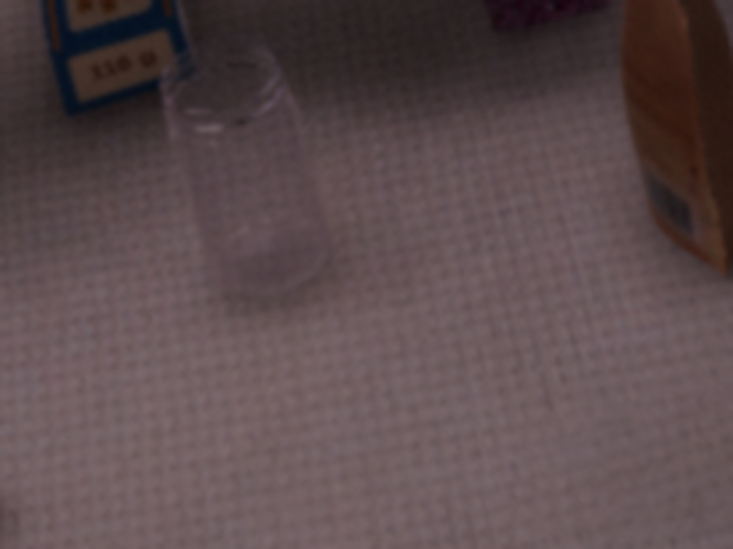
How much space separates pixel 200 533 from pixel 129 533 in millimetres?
31

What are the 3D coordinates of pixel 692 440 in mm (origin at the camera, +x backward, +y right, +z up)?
(-1393, 133, -68)

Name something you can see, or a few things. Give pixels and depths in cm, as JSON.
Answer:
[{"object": "clear plastic jar", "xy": [253, 185], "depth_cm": 146.1}, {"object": "brown spout pouch", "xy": [709, 139], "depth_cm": 142.9}]

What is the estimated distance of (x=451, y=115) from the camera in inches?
62.20

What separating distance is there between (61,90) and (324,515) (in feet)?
1.034

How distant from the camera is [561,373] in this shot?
1437 mm

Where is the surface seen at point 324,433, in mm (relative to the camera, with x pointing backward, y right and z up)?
(-1437, -18, -67)

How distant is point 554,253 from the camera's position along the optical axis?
1495 mm

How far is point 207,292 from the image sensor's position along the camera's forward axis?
4.984 ft

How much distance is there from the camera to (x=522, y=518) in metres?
1.378

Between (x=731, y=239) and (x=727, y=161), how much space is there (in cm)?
3.6

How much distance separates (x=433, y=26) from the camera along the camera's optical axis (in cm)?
163.2

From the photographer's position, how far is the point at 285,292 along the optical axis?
59.41 inches

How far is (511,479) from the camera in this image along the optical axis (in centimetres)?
139.6

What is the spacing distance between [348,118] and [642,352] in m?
0.225
